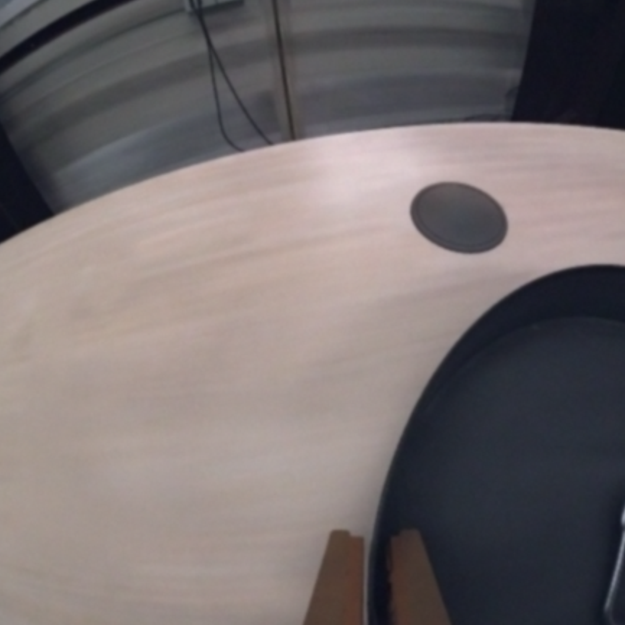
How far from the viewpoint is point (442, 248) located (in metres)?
0.147

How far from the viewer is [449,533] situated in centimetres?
7.3

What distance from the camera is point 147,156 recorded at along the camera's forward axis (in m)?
1.067

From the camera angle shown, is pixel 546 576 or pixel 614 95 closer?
pixel 546 576

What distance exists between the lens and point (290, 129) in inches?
42.05

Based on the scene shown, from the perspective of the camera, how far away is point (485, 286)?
0.134 meters

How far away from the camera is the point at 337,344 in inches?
5.16

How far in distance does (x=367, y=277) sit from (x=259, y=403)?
0.219 ft

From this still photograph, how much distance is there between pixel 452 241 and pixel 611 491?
12.0cm

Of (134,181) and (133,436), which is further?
(134,181)

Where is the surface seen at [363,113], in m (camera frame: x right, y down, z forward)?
(0.149, -0.667, 1.038)

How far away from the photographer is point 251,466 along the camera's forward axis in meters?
0.112

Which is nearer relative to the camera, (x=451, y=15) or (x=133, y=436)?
(x=133, y=436)

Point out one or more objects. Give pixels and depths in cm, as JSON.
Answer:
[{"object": "cable grommet", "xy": [440, 205], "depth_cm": 15.8}]

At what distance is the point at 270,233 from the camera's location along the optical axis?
16.4 cm

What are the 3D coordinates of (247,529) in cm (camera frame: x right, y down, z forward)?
(-2.4, 7.2, 10.2)

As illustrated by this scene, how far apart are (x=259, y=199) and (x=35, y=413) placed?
0.161 metres

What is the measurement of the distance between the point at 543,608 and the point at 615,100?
1458 millimetres
